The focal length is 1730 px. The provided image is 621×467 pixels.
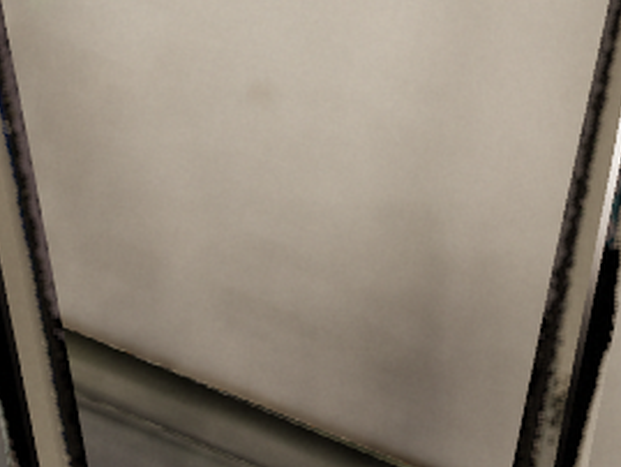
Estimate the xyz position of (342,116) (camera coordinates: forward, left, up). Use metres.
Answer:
(0.211, -0.004, 0.014)

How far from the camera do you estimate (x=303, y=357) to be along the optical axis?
21.8cm

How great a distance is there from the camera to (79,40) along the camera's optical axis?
0.210 metres

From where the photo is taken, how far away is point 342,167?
21.2cm

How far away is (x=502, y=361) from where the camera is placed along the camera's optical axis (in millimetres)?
216

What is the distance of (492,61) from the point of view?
0.683 ft

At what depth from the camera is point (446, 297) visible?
0.215 meters

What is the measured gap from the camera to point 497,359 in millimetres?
216

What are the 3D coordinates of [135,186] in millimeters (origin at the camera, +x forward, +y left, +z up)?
(214, 22, 6)

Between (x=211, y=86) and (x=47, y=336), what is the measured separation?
0.175ft

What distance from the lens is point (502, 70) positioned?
20.8 cm

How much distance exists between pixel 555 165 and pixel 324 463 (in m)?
0.058

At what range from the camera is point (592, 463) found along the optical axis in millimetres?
219

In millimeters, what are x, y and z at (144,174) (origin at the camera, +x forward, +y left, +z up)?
(214, 20, 7)

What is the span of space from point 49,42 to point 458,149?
51 millimetres
